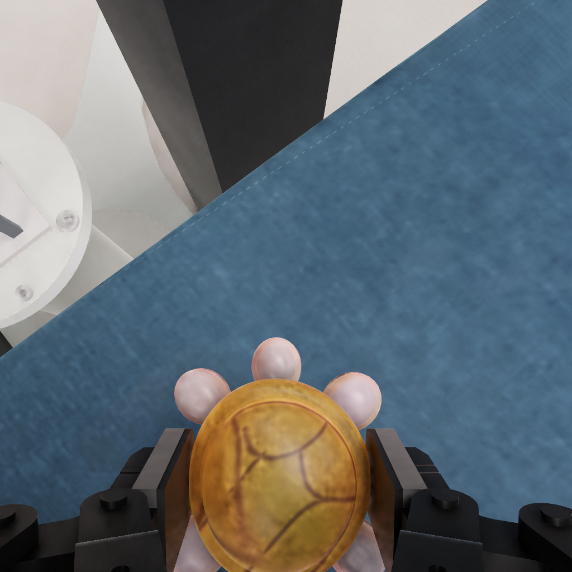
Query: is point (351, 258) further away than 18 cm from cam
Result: yes
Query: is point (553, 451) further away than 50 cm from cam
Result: no
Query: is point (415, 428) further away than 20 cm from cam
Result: yes
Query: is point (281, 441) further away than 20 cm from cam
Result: no
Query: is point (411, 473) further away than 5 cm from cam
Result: yes
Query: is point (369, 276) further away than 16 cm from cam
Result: yes
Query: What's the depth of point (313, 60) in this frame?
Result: around 49.1 cm
